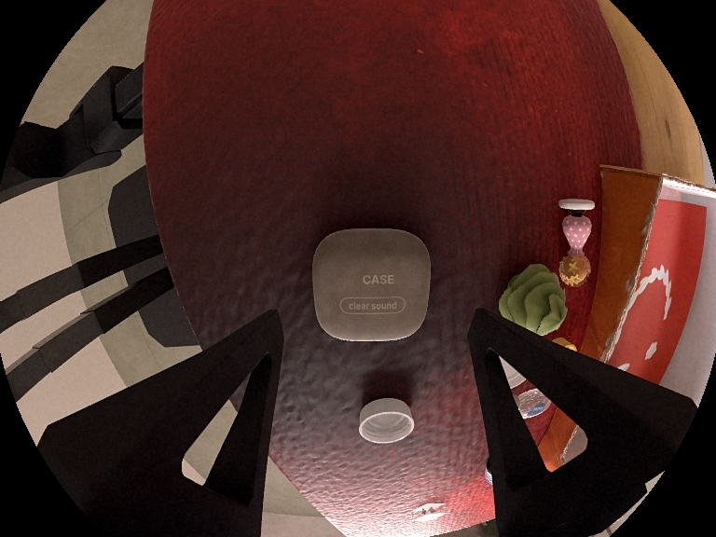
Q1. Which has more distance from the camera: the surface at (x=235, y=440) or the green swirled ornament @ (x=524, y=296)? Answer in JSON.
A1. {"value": "green swirled ornament @ (x=524, y=296)"}

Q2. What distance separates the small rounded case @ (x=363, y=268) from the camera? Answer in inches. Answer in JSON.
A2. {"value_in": 3.8}

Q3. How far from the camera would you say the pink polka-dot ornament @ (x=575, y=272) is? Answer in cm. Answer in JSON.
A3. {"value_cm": 10.3}

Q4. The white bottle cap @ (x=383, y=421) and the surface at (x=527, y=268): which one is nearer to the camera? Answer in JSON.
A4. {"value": "surface at (x=527, y=268)"}

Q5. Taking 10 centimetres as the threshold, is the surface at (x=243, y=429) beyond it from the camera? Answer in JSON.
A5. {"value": false}

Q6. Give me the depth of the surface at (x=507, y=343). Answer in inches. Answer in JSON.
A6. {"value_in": 2.4}

